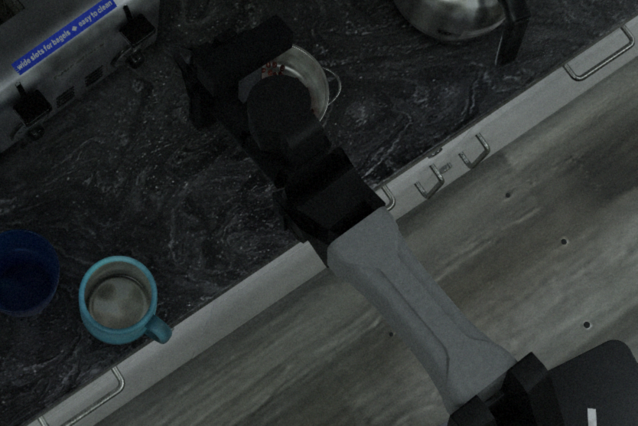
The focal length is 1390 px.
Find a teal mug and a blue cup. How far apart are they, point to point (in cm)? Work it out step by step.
Teal mug: pixel (105, 297), depth ≈ 153.3 cm
Blue cup: pixel (21, 268), depth ≈ 153.8 cm
Offset in the image plane ≈ 9.8 cm
Depth offset = 153.8 - 153.3 = 0.5 cm
Straight-line distance = √(offset in the image plane² + depth offset²) = √(9.8² + 0.5²) = 9.8 cm
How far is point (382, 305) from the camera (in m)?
1.218
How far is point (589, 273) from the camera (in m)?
2.485
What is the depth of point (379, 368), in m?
2.397
